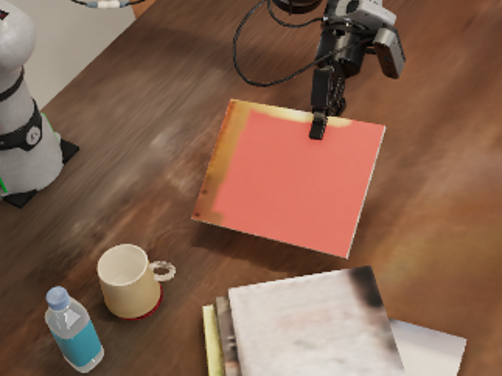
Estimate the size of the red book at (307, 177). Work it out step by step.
True span ≈ 25.7 cm
Endpoints: (213, 153), (366, 192)
Span in the image = √((366 − 213)² + (192 − 153)²) = 158 px
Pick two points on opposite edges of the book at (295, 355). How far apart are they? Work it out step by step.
True span ≈ 21.3 cm
Endpoints: (239, 365), (394, 339)
Span in the image = √((394 − 239)² + (365 − 339)²) = 157 px
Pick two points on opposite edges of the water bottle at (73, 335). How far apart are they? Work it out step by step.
True span ≈ 5.9 cm
Endpoints: (57, 344), (92, 326)
Span in the image = √((92 − 57)² + (344 − 326)²) = 39 px
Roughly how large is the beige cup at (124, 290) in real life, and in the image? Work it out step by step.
True span ≈ 10.9 cm
Endpoints: (113, 313), (144, 252)
Span in the image = √((144 − 113)² + (313 − 252)²) = 68 px
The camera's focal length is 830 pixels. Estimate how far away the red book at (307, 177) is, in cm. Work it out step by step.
Depth = focal length × true span / span in the image = 830 × 25.7 / 158 = 135.0 cm
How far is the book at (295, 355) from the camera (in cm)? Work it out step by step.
Depth = focal length × true span / span in the image = 830 × 21.3 / 157 = 112.6 cm
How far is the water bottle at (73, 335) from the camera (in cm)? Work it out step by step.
Depth = focal length × true span / span in the image = 830 × 5.9 / 39 = 125.6 cm
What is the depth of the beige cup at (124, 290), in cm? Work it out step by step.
Depth = focal length × true span / span in the image = 830 × 10.9 / 68 = 133.0 cm
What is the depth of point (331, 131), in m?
1.283
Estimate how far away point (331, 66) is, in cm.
127.7
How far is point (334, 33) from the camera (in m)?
1.300
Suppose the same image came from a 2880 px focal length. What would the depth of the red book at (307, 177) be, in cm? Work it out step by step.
Depth = focal length × true span / span in the image = 2880 × 25.7 / 158 = 468.5 cm
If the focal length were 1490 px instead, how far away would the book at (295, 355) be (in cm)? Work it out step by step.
Depth = focal length × true span / span in the image = 1490 × 21.3 / 157 = 202.1 cm
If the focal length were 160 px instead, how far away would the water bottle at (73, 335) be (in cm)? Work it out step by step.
Depth = focal length × true span / span in the image = 160 × 5.9 / 39 = 24.2 cm
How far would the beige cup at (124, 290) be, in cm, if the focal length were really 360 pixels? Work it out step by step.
Depth = focal length × true span / span in the image = 360 × 10.9 / 68 = 57.7 cm
